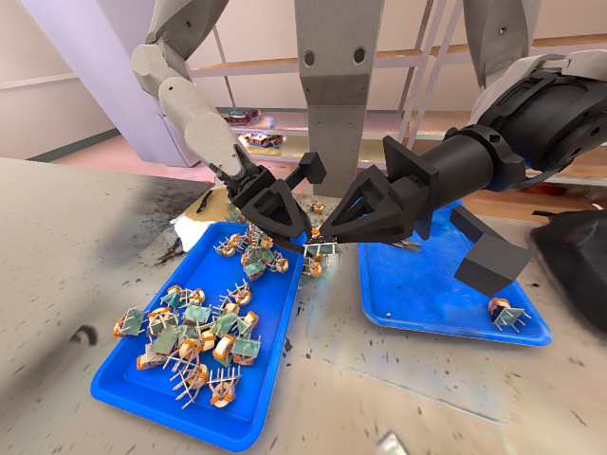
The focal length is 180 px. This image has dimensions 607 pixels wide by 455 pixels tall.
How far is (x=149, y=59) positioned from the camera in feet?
1.363

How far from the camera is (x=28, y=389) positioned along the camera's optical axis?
26.9cm

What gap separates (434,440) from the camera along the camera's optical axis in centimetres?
20.9

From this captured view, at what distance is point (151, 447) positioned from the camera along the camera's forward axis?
0.724 ft

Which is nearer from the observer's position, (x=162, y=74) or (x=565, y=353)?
(x=565, y=353)

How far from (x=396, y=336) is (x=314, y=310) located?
0.134 m

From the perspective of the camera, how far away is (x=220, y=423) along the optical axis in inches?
8.58

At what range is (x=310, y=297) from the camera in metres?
0.334

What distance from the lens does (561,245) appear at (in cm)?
33.2

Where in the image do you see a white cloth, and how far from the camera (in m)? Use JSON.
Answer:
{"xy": [192, 230], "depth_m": 0.448}

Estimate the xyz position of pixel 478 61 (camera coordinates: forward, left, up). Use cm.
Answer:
(42.1, -40.9, 38.9)

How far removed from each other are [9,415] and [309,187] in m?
1.156

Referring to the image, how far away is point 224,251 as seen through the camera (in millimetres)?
398

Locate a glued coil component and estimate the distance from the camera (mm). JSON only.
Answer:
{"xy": [317, 240], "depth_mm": 190}

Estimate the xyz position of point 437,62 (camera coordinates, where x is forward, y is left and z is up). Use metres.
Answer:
(0.800, -0.597, 0.736)

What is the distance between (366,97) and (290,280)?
1.741ft

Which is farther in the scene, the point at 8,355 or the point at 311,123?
the point at 311,123

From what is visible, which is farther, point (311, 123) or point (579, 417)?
point (311, 123)

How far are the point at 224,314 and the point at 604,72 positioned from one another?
450 mm
